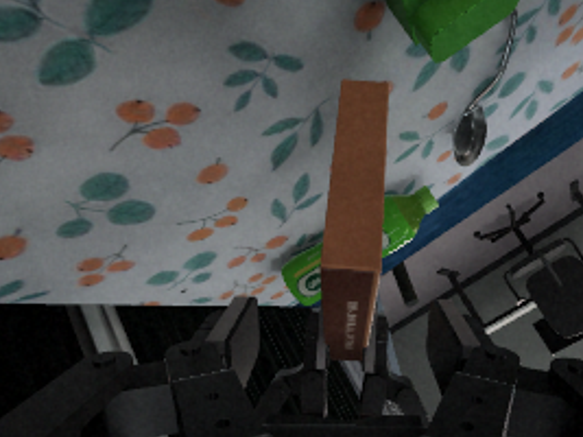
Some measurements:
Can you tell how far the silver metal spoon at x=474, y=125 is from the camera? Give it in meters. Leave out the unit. 0.478
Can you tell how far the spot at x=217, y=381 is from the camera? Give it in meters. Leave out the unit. 0.089
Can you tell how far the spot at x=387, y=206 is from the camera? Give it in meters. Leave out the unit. 0.527
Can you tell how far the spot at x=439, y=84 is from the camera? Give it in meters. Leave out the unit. 0.413
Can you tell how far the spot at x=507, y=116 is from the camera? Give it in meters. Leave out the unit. 0.520
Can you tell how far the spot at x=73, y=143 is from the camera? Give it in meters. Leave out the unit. 0.309
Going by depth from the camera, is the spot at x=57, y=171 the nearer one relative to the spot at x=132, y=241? Yep.
